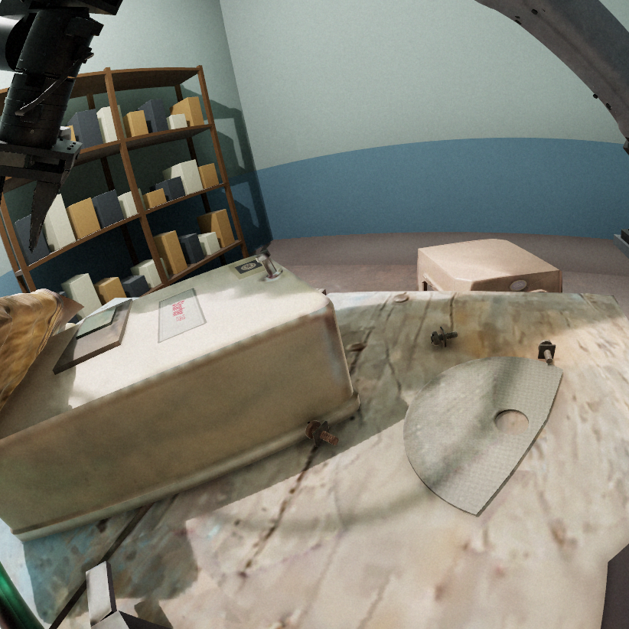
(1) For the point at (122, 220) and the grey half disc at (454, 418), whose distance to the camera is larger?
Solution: The point at (122, 220)
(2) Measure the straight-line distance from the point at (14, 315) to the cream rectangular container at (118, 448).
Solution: About 7.2 cm
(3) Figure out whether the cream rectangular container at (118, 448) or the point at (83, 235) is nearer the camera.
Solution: The cream rectangular container at (118, 448)
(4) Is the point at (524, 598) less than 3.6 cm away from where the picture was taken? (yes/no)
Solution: No
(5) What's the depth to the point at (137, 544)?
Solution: About 10.8 cm
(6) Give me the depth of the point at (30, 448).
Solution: About 9.9 cm
